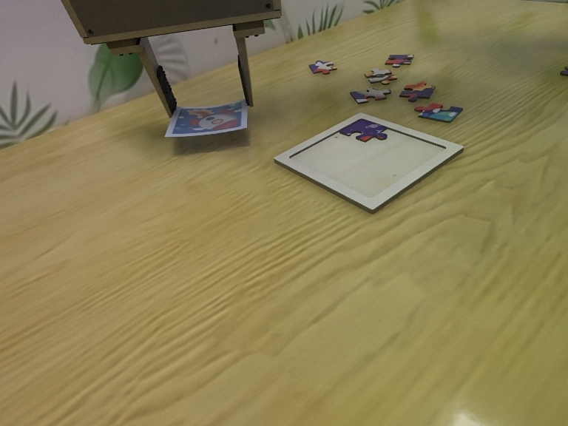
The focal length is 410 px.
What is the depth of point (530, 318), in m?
0.205
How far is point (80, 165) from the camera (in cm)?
39.9
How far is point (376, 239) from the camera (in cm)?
26.4
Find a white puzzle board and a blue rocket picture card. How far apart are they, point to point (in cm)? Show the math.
White puzzle board: at (384, 172), depth ~ 31.8 cm
Blue rocket picture card: at (237, 113), depth ~ 40.3 cm
Offset in the image plane ~ 14.0 cm
Depth offset = 40.3 - 31.8 = 8.5 cm
Total distance = sqrt(offset in the image plane**2 + depth offset**2) = sqrt(14.0**2 + 8.5**2) = 16.4 cm
